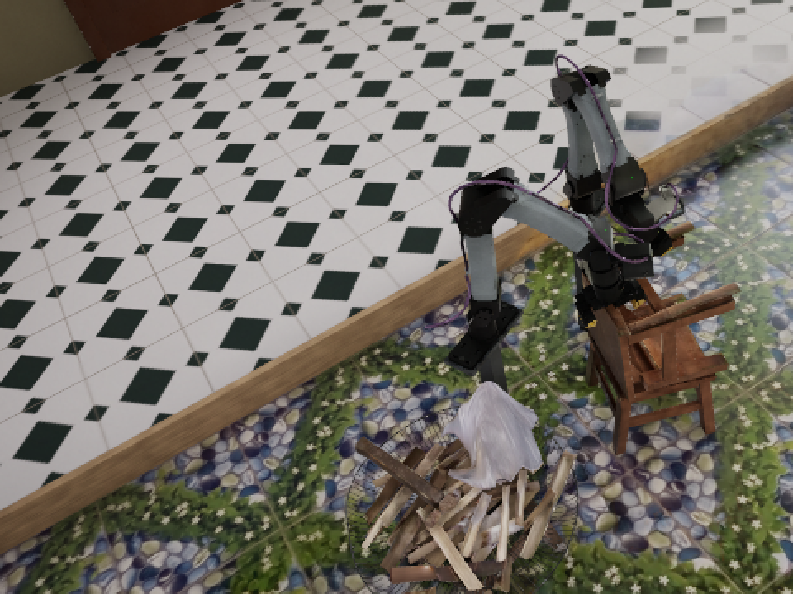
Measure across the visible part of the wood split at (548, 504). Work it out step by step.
Physical size: about 23.6 cm
Edges: (525, 559), (570, 454)
Size in the image = sqrt((570 - 525)^2 + (559 - 454)^2) = 114 px
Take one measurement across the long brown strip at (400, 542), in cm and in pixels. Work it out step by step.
Physical size: about 16.6 cm
Edges: (385, 570), (424, 501)
Size in the image = sqrt((424 - 385)^2 + (570 - 501)^2) = 79 px
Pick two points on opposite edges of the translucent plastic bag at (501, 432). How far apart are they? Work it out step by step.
Physical size: about 21.6 cm
Edges: (467, 483), (521, 404)
Size in the image = sqrt((521 - 467)^2 + (483 - 404)^2) = 96 px
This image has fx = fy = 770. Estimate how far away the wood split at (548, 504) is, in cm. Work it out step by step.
Distance from the camera = focal length * physical size / size in the image = 770 * 23.6 / 114 = 159.4 cm
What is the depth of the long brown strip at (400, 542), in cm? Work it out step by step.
Distance from the camera = focal length * physical size / size in the image = 770 * 16.6 / 79 = 161.8 cm
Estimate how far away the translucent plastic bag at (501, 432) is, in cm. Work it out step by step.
Distance from the camera = focal length * physical size / size in the image = 770 * 21.6 / 96 = 173.2 cm
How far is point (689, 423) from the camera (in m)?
2.035
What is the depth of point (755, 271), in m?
2.358
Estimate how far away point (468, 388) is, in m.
2.223
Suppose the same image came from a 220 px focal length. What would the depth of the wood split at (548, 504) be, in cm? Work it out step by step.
Distance from the camera = focal length * physical size / size in the image = 220 * 23.6 / 114 = 45.5 cm
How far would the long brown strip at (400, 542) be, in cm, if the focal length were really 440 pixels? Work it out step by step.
Distance from the camera = focal length * physical size / size in the image = 440 * 16.6 / 79 = 92.5 cm
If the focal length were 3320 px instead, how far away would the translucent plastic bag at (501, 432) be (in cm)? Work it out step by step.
Distance from the camera = focal length * physical size / size in the image = 3320 * 21.6 / 96 = 747.0 cm
